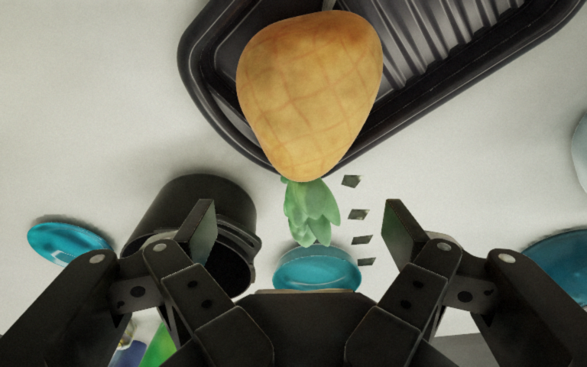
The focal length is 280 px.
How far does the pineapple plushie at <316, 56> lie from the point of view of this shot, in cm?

Roughly 14 cm.

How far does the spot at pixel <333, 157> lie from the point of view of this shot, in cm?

Roughly 17 cm.

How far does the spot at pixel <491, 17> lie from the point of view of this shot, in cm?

Roughly 19 cm.

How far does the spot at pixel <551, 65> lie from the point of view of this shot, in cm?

Roughly 22 cm.

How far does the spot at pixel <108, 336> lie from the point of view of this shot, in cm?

Roughly 9 cm.

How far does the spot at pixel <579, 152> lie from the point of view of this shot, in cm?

Roughly 25 cm.

